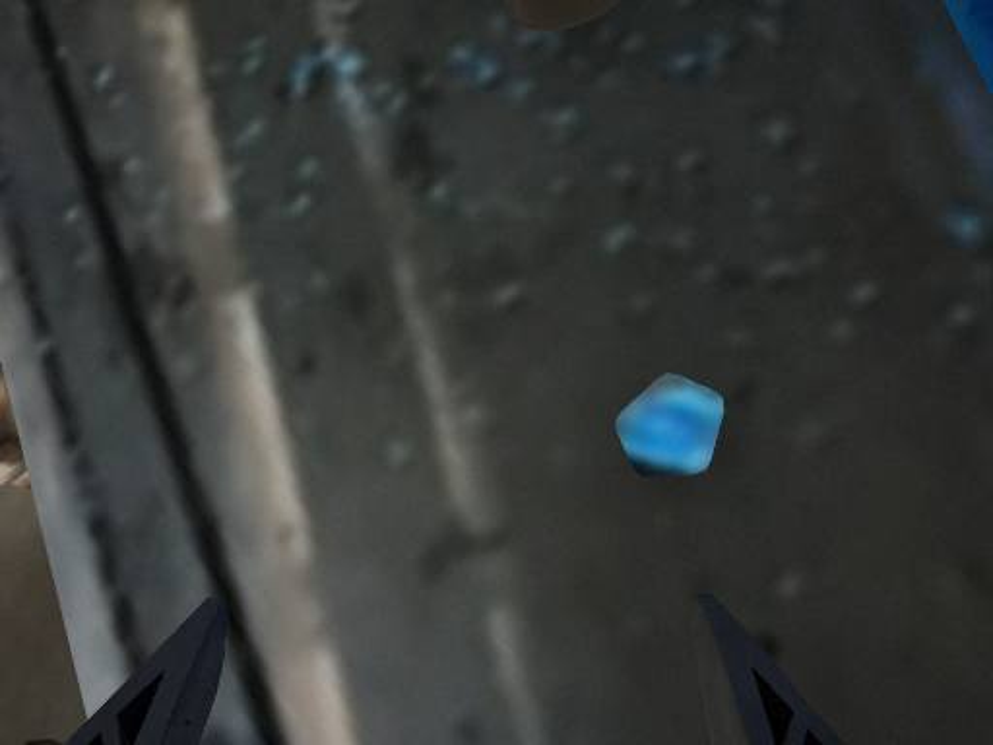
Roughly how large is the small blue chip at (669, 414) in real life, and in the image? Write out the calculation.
True span ≈ 1.7 cm
Endpoints: (652, 479), (680, 376)
Span in the image = √((680 - 652)² + (479 - 376)²) = 107 px
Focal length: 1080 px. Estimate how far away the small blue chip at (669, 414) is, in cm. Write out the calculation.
Depth = focal length · true span / span in the image = 1080 · 1.7 / 107 = 17.2 cm
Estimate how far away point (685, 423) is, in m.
0.174
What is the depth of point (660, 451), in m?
0.174
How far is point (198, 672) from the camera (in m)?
0.098
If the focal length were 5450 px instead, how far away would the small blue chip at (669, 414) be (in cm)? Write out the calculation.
Depth = focal length · true span / span in the image = 5450 · 1.7 / 107 = 86.6 cm
